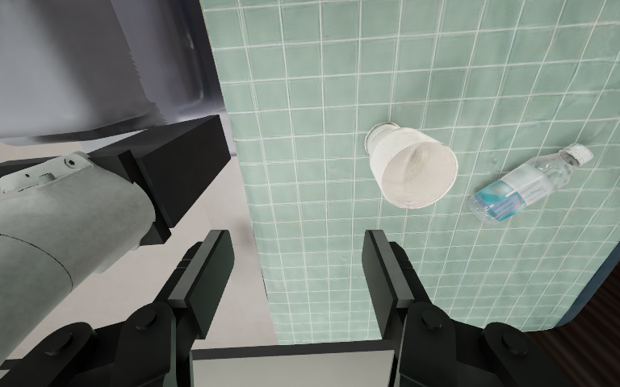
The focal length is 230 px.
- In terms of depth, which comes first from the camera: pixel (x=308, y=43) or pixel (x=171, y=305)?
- Pixel (x=171, y=305)
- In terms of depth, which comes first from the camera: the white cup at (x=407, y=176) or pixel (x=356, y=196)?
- The white cup at (x=407, y=176)
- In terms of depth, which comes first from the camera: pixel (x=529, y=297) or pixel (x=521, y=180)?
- Pixel (x=521, y=180)
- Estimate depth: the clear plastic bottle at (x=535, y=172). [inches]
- ~13.1 in
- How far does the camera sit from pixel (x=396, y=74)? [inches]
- ~12.1 in
